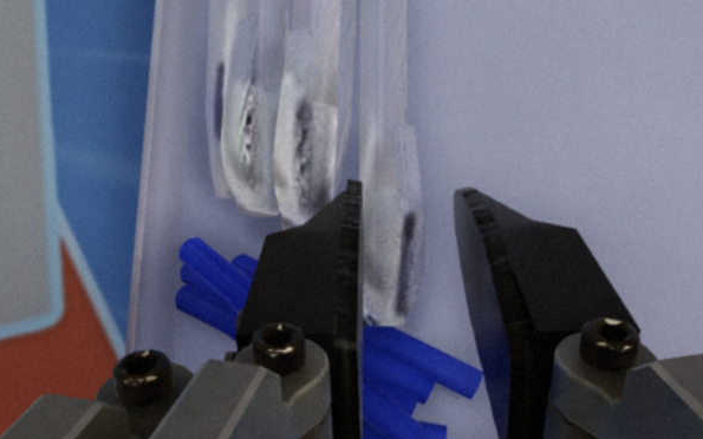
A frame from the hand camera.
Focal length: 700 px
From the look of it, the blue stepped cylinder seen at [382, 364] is 14 centimeters from the camera.
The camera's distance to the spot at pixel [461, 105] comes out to 15 centimeters.
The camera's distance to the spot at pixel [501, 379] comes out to 9 centimeters.
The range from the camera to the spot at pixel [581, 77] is 15 centimeters.
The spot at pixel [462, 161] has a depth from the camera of 15 centimeters.
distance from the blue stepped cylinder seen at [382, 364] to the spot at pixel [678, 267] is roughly 6 centimeters
